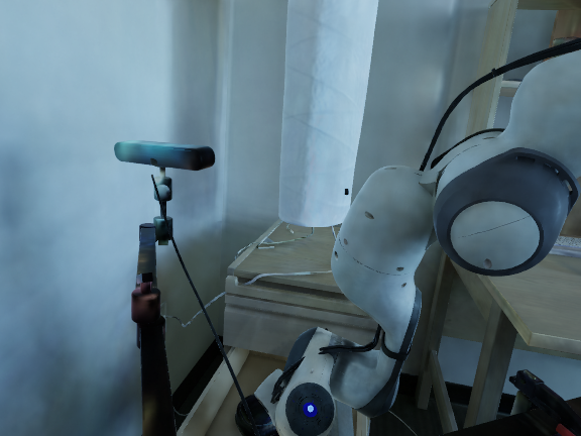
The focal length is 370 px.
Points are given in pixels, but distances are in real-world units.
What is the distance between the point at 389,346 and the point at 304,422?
16.0 centimetres

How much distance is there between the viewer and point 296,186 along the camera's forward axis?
0.976 meters

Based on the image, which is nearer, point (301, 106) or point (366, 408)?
point (366, 408)

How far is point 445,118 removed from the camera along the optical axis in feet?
1.399

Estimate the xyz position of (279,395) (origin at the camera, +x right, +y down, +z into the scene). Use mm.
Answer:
(-18, 308, 650)

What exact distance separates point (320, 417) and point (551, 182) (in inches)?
16.34

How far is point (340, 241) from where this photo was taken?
478 mm

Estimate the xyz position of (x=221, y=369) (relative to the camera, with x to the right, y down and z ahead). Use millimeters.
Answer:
(-165, 364, 896)

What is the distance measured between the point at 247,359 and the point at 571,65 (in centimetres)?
104.1

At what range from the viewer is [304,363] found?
58.5 cm

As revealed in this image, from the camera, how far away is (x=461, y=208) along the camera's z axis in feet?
1.065

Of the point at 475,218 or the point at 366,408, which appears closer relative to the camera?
the point at 475,218

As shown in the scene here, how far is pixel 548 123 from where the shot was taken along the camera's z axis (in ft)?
1.042

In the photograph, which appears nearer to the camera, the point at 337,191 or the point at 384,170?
the point at 384,170

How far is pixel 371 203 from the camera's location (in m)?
0.428

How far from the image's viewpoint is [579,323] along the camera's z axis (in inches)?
27.46

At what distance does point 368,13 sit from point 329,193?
1.493ft
